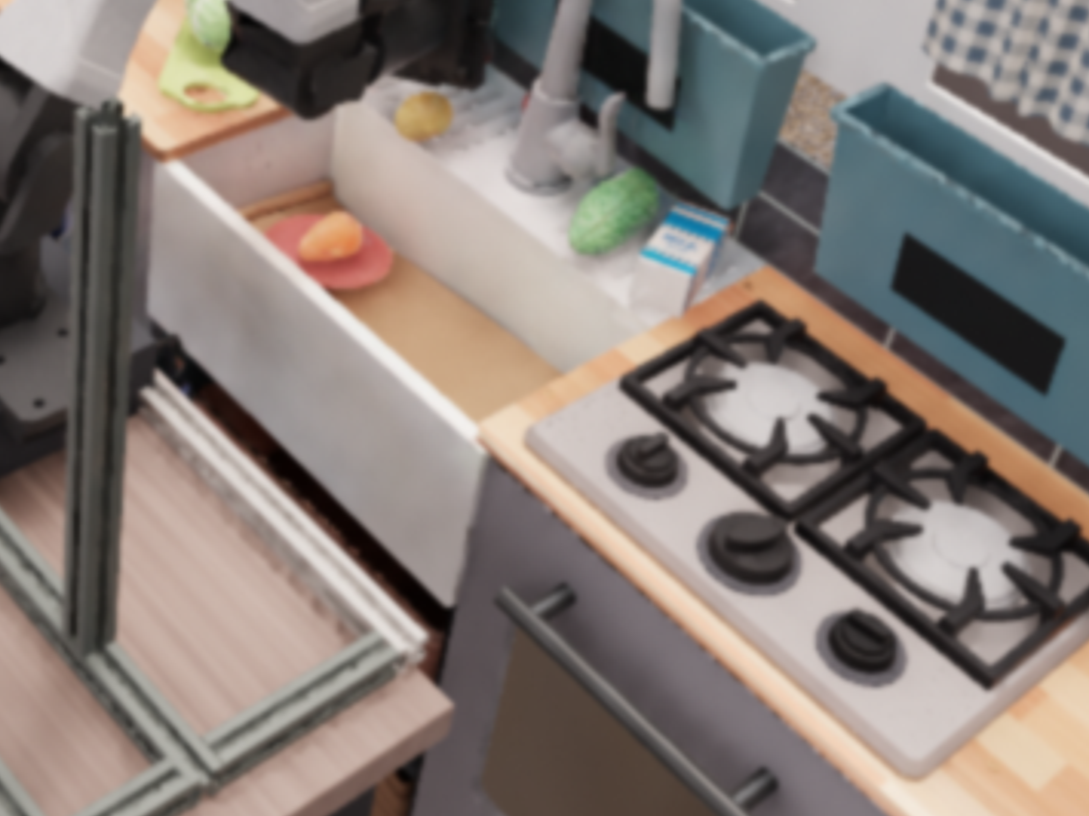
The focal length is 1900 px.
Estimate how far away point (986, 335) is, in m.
1.118
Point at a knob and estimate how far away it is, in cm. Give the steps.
Location: (768, 559)
Edges: (709, 549), (794, 549)
Span in the image = 794 − 709 = 85 px
Physical span ≈ 4.8 cm
Distance = focal length × physical span / span in the image = 1900 × 4.8 / 85 = 107.3 cm
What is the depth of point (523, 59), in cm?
142.4
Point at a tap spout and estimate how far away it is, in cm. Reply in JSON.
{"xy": [664, 69], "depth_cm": 121.0}
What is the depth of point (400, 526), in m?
1.229
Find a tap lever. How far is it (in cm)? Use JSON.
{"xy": [599, 164], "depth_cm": 128.5}
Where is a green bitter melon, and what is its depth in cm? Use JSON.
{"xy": [615, 213], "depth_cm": 126.4}
